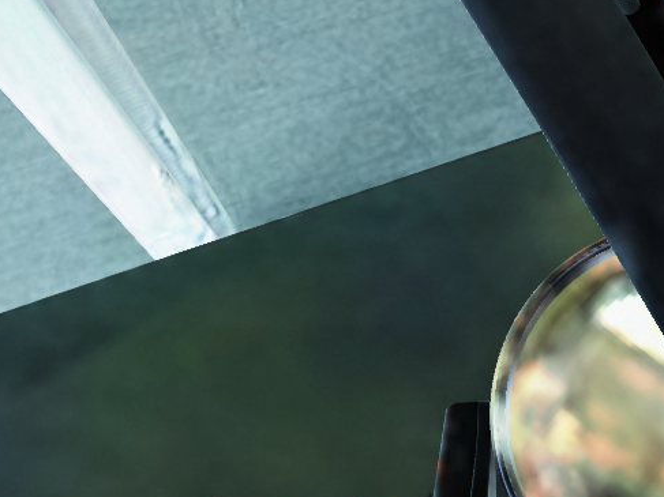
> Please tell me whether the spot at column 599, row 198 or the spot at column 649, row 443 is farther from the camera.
the spot at column 649, row 443
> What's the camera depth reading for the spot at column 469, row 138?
103.9 centimeters, roughly.
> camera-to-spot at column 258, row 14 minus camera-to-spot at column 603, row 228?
The spot at column 258, row 14 is 103.7 centimeters farther back.
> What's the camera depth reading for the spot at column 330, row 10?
Close to 112.7 centimeters.
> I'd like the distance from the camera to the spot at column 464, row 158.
Its depth is about 21.5 centimeters.
